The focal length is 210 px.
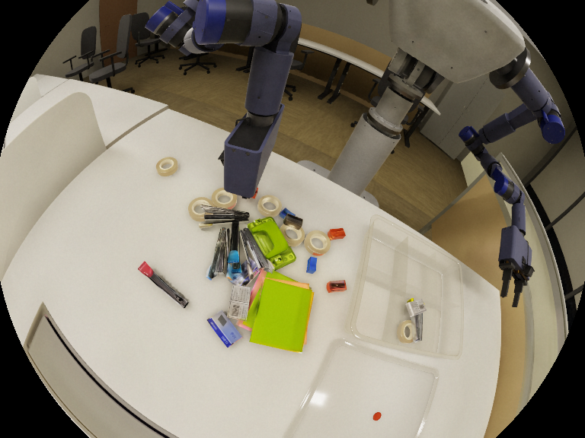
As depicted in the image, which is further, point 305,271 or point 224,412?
point 305,271

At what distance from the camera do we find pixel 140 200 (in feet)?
1.110

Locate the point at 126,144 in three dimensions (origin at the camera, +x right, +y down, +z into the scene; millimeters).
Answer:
(-448, -203, 405)

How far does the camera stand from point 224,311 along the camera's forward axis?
28.2 centimetres

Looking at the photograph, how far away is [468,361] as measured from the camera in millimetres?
305

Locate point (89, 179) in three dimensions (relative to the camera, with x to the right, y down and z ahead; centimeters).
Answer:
(-49.3, -9.7, 32.0)

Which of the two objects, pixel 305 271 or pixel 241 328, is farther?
pixel 305 271

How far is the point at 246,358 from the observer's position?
0.251 meters

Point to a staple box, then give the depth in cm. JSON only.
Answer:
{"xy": [222, 331], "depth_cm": 25.6}

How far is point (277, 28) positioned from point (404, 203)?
1.963 meters

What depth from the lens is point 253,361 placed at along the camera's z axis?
25.1 cm

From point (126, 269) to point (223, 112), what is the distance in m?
2.005

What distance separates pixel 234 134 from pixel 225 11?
147 millimetres

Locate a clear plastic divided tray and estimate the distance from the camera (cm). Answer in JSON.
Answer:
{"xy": [385, 249], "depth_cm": 42.9}

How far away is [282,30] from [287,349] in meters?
0.392

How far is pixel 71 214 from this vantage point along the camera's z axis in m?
0.265

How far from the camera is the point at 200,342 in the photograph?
245 mm

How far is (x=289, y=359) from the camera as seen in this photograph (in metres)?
0.265

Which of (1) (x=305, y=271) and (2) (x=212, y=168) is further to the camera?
(2) (x=212, y=168)
